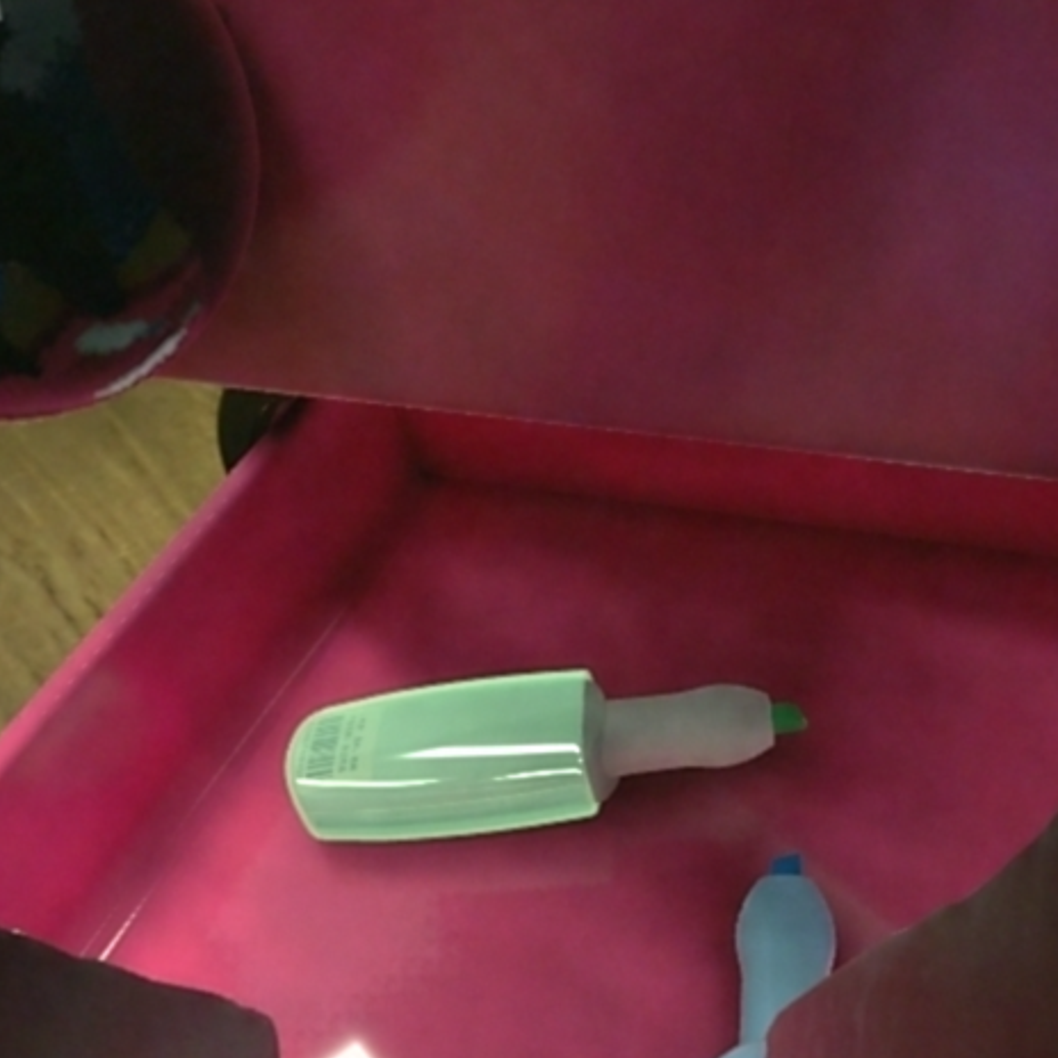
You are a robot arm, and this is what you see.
A ruler laid along the green highlighter at (477, 742) would read about 0.080 meters.
The green highlighter at (477, 742) has a depth from the camera of 0.197 meters.
